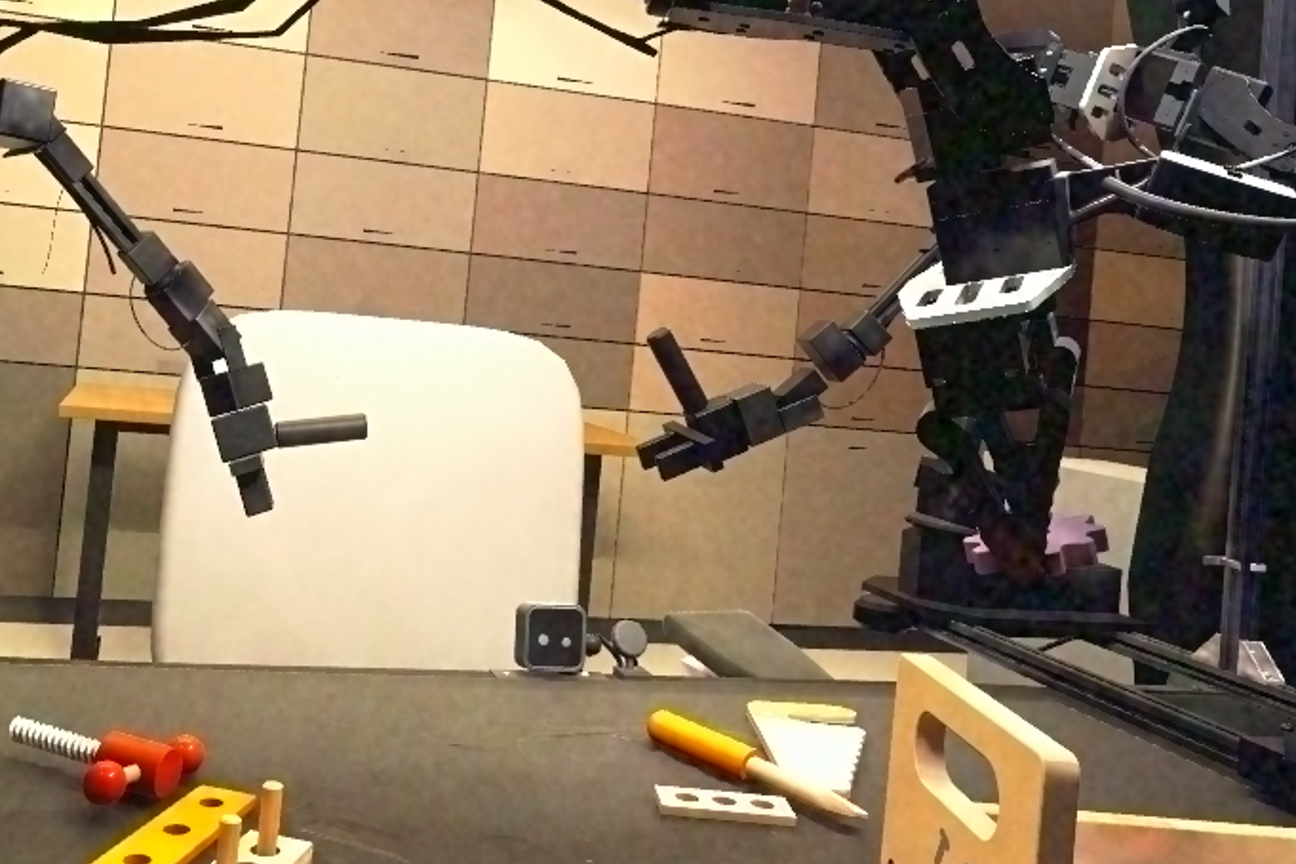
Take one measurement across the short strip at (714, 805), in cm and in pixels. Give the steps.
Real size ≈ 7.2 cm
Endpoints: (656, 800), (793, 812)
Size in pixels = √((793 - 656)² + (812 - 800)²) = 138 px
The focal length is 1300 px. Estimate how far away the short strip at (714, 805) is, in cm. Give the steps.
Depth = focal length · real size / size in pixels = 1300 · 7.2 / 138 = 67.8 cm
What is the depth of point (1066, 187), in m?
0.496
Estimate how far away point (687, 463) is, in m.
1.155
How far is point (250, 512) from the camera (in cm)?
112.6
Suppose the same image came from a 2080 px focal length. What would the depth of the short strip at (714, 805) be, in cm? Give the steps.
Depth = focal length · real size / size in pixels = 2080 · 7.2 / 138 = 108.5 cm
